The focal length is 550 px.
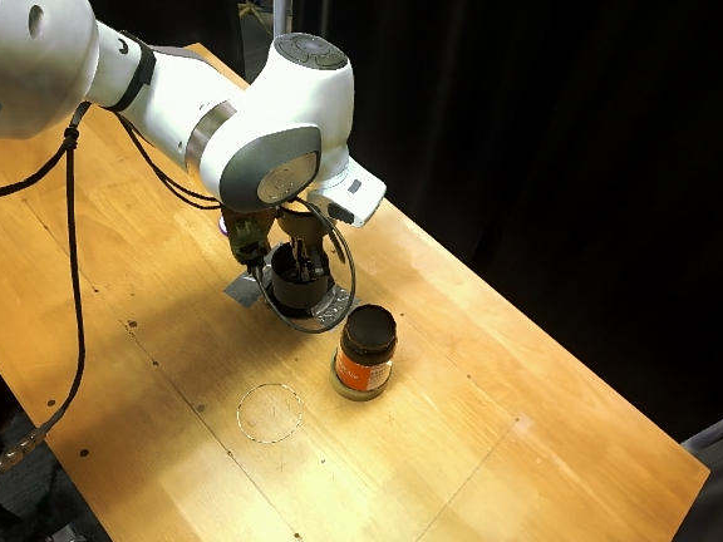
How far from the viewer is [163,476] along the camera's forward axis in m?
0.654

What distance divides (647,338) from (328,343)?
24.84 inches

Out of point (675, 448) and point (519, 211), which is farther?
point (519, 211)

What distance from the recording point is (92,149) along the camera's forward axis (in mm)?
953

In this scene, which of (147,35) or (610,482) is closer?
(610,482)

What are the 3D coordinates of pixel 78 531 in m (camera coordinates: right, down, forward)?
(-0.681, 0.630, 1.384)

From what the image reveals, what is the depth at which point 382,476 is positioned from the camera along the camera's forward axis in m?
0.672

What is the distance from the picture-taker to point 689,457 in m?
0.719

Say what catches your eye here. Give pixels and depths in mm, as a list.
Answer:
- beige tape roll [344,393]: 719 mm
- jar [362,356]: 644 mm

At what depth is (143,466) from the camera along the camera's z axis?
659mm

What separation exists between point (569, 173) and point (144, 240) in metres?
0.723

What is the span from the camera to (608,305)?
101.7 cm

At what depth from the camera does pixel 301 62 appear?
482 millimetres

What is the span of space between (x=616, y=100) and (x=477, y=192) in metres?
0.323

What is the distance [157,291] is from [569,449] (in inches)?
24.01

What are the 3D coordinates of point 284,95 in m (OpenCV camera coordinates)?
(-0.066, -0.153, 0.484)

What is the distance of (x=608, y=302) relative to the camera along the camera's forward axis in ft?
3.328

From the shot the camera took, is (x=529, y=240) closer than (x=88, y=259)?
No
